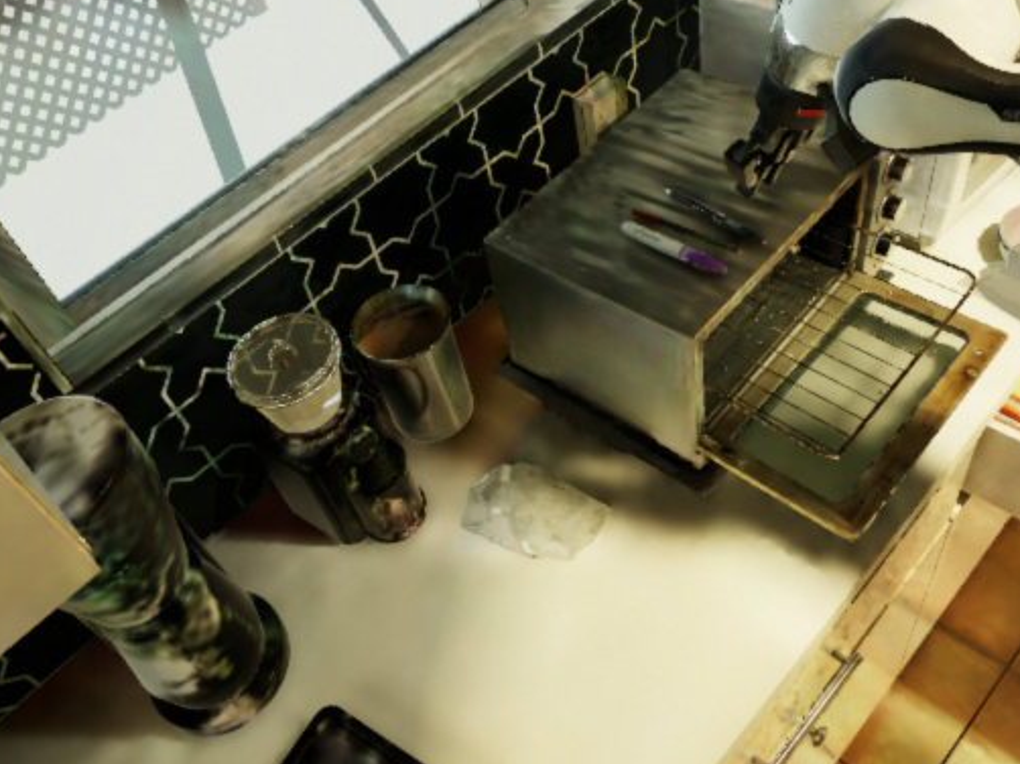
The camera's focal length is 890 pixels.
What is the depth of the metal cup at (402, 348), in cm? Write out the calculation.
Actual size: about 21.4 cm
Edge pixels: (387, 288), (426, 442)
Apparent size = sqrt((426 - 387)^2 + (442 - 288)^2) = 159 px
Depth = focal length * actual size / apparent size = 890 * 21.4 / 159 = 119.8 cm
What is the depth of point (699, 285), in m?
0.954
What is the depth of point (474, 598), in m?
1.048
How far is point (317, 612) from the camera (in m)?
1.082
